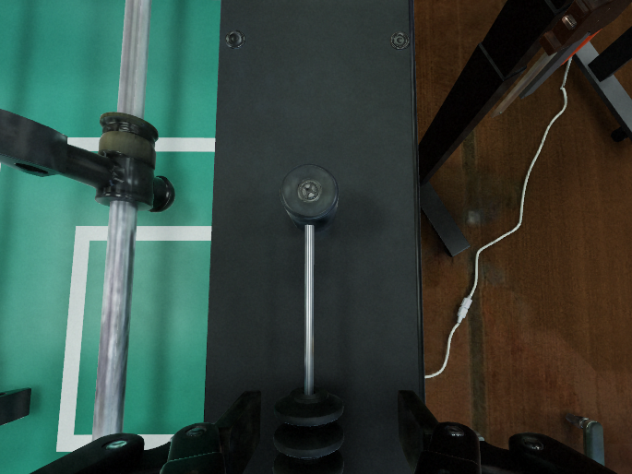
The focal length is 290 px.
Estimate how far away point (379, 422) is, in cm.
14.9
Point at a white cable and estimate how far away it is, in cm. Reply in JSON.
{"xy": [467, 302], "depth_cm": 99.0}
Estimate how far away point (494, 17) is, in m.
1.11
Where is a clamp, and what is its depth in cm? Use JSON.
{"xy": [567, 28], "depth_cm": 26.6}
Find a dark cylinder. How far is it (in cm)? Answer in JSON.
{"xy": [313, 200], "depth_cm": 12.6}
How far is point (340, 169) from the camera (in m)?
0.16
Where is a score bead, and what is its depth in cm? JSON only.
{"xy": [311, 447], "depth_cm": 11.5}
